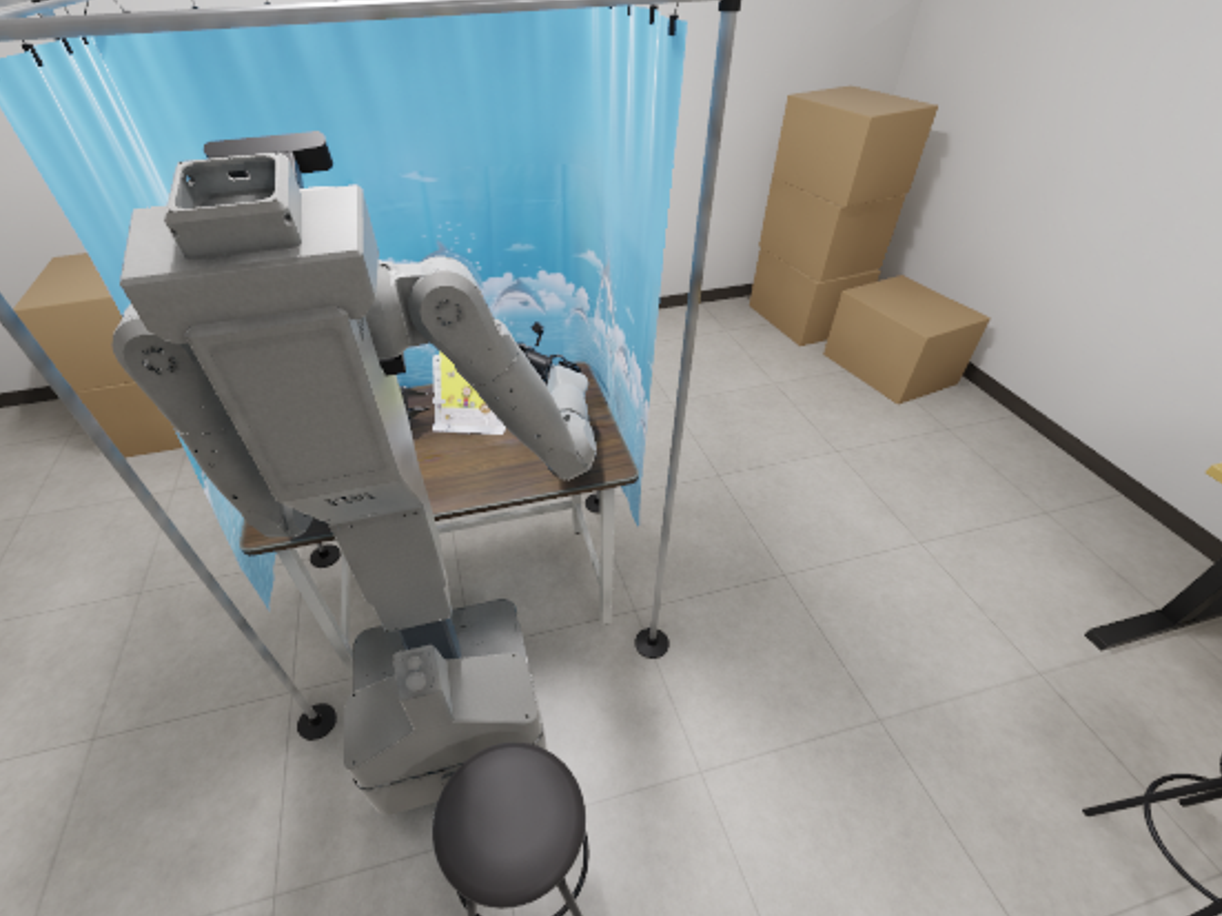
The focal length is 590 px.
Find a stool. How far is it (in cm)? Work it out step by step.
Location: (497, 861)
Edges: (434, 850), (587, 835)
Size in pixels = sqrt((587 - 434)^2 + (850 - 835)^2) = 154 px
Physical size: about 31.1 cm
Depth = focal length * physical size / size in pixels = 590 * 31.1 / 154 = 119.1 cm
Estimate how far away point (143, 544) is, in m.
2.43
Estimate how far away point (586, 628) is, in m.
2.09
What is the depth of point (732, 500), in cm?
253.0
